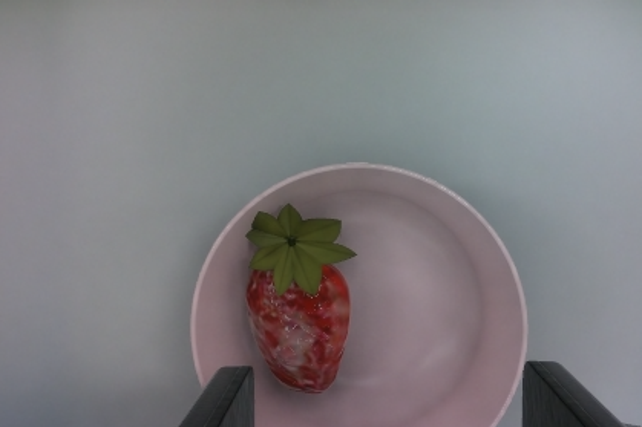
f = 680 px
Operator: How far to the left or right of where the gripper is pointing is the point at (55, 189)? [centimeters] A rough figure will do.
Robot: Left: 13 cm
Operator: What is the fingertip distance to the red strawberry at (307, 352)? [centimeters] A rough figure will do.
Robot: 14 cm
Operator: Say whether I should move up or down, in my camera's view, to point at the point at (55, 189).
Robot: Up
